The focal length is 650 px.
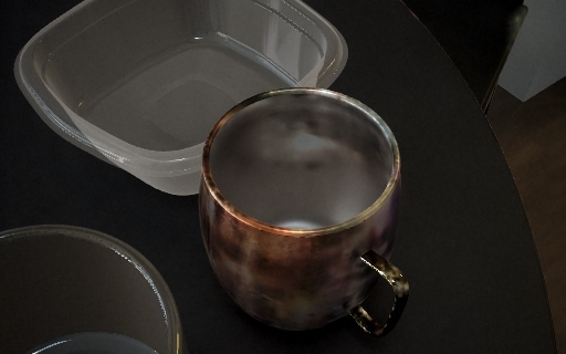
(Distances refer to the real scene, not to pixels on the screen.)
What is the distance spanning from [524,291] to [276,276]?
158 mm

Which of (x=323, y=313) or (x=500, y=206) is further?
(x=500, y=206)

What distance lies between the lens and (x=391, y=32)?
502 mm

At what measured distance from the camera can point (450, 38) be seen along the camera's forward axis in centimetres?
102.0

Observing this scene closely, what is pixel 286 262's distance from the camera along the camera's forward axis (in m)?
0.269

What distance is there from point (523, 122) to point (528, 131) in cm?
2.8

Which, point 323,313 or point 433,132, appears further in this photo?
point 433,132

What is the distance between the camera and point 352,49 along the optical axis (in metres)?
0.489

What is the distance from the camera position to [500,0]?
108.9 cm

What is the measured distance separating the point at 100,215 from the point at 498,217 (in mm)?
239

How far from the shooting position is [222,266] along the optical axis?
29.4 centimetres

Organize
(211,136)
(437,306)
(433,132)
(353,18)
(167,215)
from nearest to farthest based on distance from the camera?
1. (211,136)
2. (437,306)
3. (167,215)
4. (433,132)
5. (353,18)

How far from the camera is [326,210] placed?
0.373m

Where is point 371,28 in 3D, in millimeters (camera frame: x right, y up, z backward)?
(70, 116, -506)

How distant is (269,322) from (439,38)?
802 mm

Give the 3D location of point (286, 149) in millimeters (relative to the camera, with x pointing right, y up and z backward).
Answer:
(2, 15, -351)

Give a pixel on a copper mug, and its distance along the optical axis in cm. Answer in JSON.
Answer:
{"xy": [322, 249], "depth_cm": 26.5}

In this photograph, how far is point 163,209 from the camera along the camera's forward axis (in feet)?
1.284
